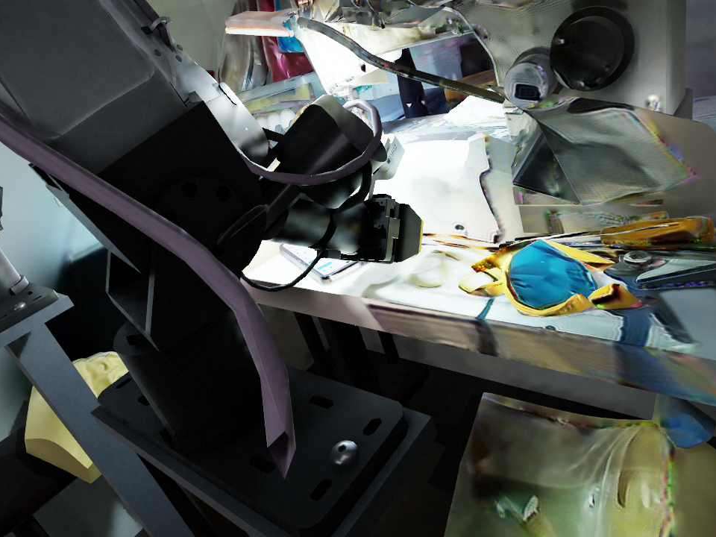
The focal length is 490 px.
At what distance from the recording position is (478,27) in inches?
17.22

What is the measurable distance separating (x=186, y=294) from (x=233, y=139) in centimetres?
22.4

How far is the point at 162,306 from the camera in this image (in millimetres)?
195

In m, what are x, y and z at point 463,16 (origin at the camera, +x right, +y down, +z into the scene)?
(0.095, -0.227, 0.440)

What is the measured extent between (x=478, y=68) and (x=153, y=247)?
2.719 ft

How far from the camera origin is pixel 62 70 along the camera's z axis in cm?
17.2

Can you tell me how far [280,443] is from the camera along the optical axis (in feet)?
0.45

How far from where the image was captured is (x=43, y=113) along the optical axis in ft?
0.56

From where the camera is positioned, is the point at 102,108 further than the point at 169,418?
No

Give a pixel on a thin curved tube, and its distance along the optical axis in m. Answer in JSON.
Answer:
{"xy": [302, 23], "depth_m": 0.458}

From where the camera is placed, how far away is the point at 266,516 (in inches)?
7.91

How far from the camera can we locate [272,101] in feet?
3.48

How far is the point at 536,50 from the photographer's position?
40.7 centimetres

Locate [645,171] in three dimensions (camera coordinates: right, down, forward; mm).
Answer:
(236, -80, 399)

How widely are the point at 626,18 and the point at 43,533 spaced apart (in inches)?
41.43

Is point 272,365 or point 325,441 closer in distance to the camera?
point 272,365

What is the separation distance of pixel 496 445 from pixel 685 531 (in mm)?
174

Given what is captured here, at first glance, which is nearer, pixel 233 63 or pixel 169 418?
pixel 169 418
